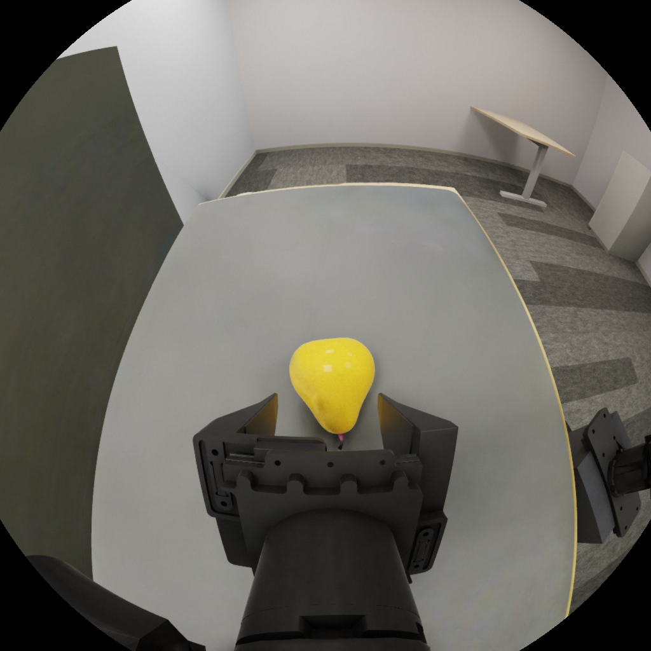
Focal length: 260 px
**What's the depth to the yellow pear @ 339,394?**
~20.4 cm

**What is the depth value of the spot at pixel 507,301?**
~31.6 cm

**How far away does the spot at pixel 224,255 sit from the point where this was shot?**
~40.1 cm

**Let me know the depth of the spot at pixel 312,206.**
~46.3 cm

**What's the depth to the spot at pixel 157,207?**
~59.5 cm

**is the camera less than 30 cm away from the spot at pixel 210,274
(yes/no)**
no

**From the camera, how far is the spot at pixel 466,508?**
~18.4 cm

**Now find how far the yellow pear @ 339,394 is from the spot at pixel 460,241.**
~34.9 cm

